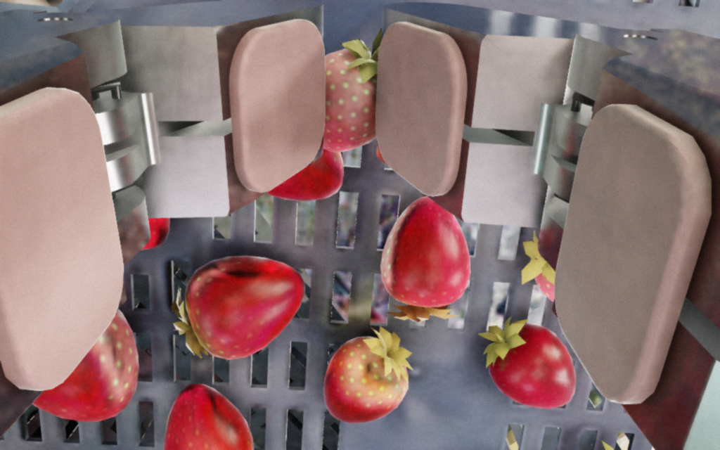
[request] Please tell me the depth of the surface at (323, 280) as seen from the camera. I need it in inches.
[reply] 8.4 inches
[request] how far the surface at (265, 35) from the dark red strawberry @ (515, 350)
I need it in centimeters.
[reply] 13.9 centimeters
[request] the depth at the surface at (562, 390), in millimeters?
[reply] 198 millimeters
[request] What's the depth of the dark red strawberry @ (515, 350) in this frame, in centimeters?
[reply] 19.8 centimeters
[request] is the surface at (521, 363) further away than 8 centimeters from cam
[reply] yep
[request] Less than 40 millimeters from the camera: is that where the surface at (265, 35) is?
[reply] nope
